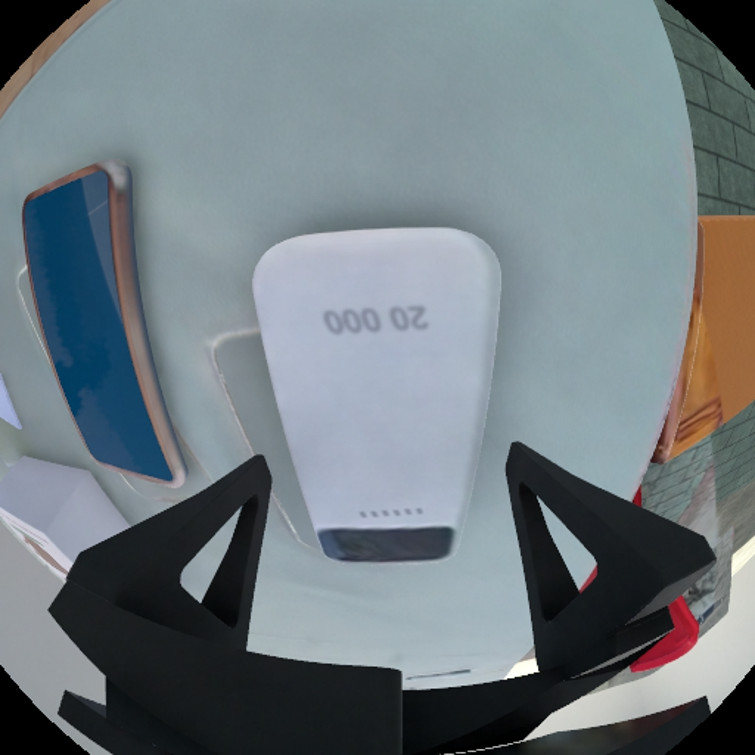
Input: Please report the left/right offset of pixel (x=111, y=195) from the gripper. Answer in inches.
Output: 4 inches to the left
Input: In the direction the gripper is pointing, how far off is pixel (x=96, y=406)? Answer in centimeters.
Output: 2 centimeters
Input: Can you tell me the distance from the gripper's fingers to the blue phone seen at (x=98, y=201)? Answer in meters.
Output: 0.15 meters
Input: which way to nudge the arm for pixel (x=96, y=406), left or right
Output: left
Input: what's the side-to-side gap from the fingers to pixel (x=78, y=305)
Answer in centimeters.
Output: 14 centimeters to the left
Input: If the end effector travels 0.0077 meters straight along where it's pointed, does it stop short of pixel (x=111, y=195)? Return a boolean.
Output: true
